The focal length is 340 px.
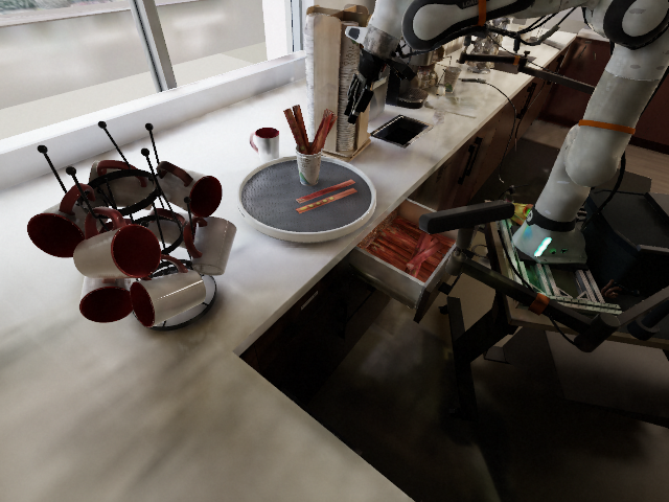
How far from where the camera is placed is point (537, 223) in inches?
40.94

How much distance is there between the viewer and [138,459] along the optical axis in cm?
57.9

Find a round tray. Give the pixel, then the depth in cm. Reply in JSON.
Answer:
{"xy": [272, 184], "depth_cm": 114.4}

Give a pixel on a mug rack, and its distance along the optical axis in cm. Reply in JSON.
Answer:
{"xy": [143, 203], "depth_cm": 58.3}

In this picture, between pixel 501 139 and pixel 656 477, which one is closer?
pixel 656 477

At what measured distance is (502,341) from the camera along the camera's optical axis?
1.76 m

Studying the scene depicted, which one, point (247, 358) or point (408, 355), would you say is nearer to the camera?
point (247, 358)

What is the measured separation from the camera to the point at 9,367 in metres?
0.69

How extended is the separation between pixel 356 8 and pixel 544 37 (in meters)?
0.63

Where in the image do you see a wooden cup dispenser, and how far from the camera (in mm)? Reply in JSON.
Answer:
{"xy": [325, 44], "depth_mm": 1070}

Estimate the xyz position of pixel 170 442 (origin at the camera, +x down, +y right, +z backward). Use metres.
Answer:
(0.337, -0.287, -0.599)

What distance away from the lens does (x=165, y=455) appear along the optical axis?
23.04 inches

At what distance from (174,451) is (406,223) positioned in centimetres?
98.2

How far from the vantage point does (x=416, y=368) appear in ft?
5.38

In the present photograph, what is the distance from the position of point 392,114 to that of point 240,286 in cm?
121.3

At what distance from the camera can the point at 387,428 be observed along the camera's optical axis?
1.44 metres

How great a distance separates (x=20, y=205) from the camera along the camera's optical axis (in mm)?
1054

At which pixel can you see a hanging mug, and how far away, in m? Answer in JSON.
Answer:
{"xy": [199, 190], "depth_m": 0.736}

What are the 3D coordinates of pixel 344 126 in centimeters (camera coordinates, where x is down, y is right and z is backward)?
(-45.3, 3.6, -123.9)

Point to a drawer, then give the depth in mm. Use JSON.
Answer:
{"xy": [392, 275], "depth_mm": 1029}

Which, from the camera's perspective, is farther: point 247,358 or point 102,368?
point 247,358

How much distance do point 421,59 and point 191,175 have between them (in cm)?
132.8
